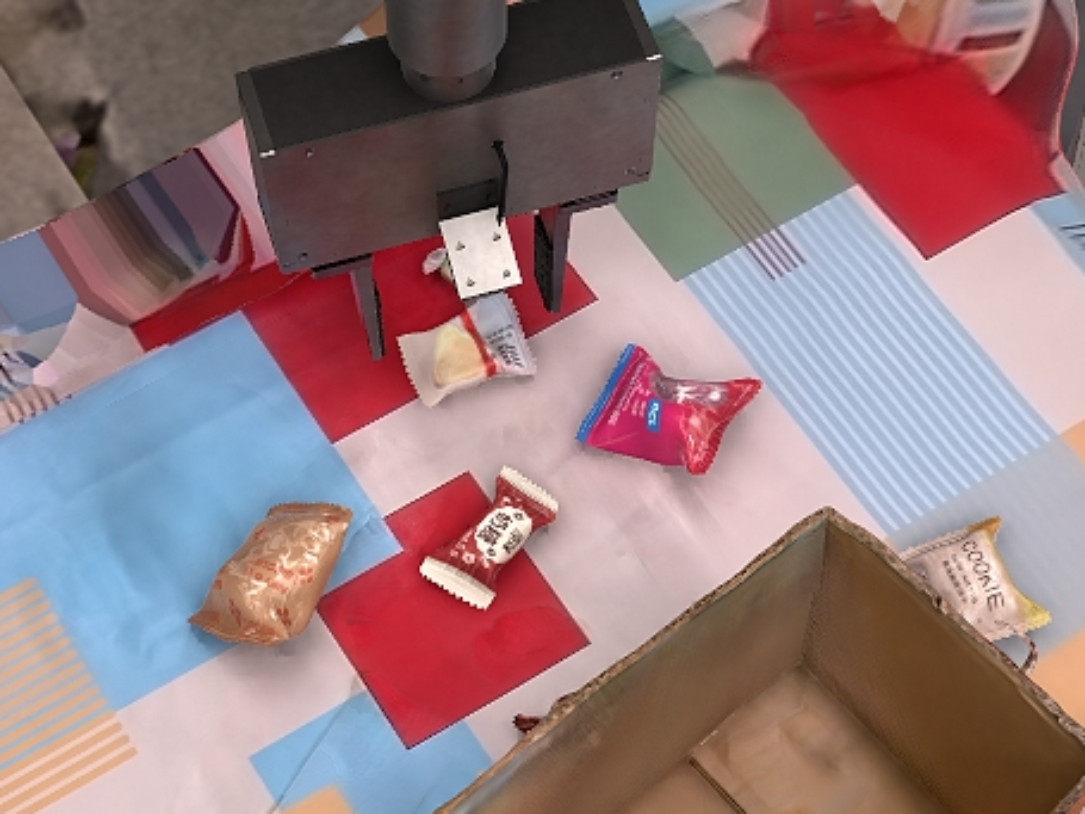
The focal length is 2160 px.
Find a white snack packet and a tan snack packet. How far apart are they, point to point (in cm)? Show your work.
White snack packet: pixel (478, 335), depth ≈ 105.6 cm
Tan snack packet: pixel (265, 571), depth ≈ 96.3 cm
Offset across the image ≈ 14.8 cm
Depth offset = 105.6 − 96.3 = 9.3 cm
Distance = √(offset across the image² + depth offset²) = √(14.8² + 9.3²) = 17.5 cm
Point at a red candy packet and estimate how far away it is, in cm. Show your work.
Pixel: (528, 512)
Edges: (449, 591), (531, 485)
Span in pixels = √((531 − 449)² + (591 − 485)²) = 134 px
Real span ≈ 6.4 cm
Depth = focal length × real span / span in pixels = 2160 × 6.4 / 134 = 103.2 cm
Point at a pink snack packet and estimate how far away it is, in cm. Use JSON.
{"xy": [633, 392], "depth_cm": 102.2}
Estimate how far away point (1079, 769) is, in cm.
81.9
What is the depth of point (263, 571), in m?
0.96
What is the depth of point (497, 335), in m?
1.05
